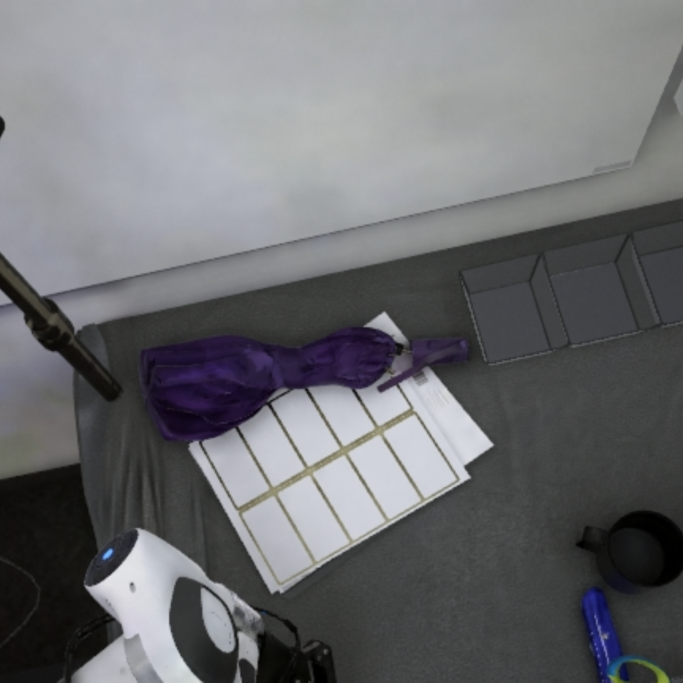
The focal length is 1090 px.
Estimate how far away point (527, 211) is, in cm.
137.0
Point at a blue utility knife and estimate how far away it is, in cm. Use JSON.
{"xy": [599, 631], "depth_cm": 124.0}
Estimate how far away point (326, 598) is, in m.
1.307
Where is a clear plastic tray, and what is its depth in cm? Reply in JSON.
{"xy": [601, 293], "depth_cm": 138.4}
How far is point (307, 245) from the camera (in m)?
1.353
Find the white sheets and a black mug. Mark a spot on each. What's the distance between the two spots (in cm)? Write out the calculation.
White sheets: pixel (307, 449), depth ≈ 136.5 cm
Black mug: pixel (650, 541), depth ≈ 125.1 cm
Difference in the image plane ≈ 39.6 cm
Depth difference = 136.5 − 125.1 = 11.4 cm
Distance = √(difference in the image plane² + depth difference²) = √(39.6² + 11.4²) = 41.2 cm
